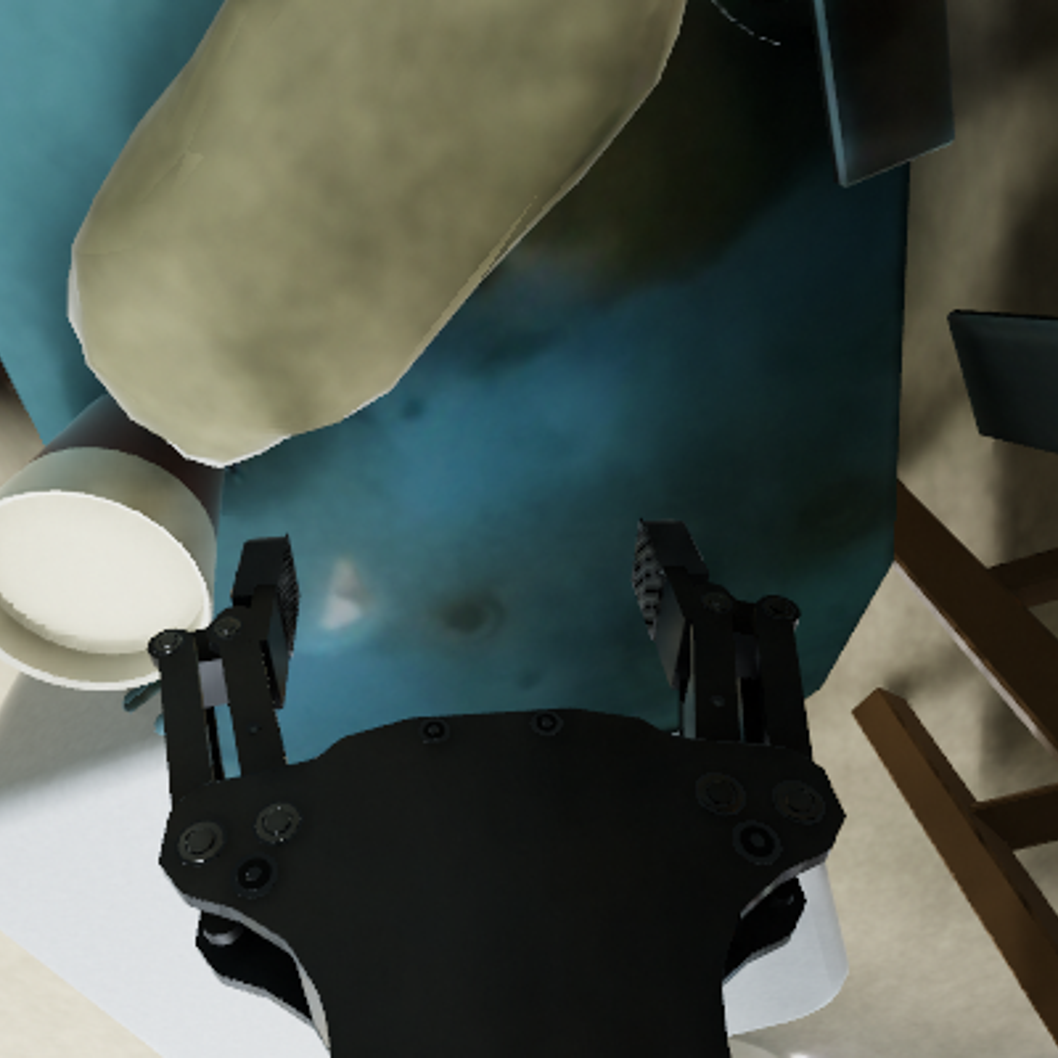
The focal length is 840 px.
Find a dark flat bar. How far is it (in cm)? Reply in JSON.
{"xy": [890, 93], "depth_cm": 18.7}
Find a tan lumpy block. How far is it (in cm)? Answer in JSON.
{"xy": [215, 337], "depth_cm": 16.9}
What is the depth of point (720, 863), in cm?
10.6
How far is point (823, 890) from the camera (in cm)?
56.8
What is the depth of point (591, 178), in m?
0.23
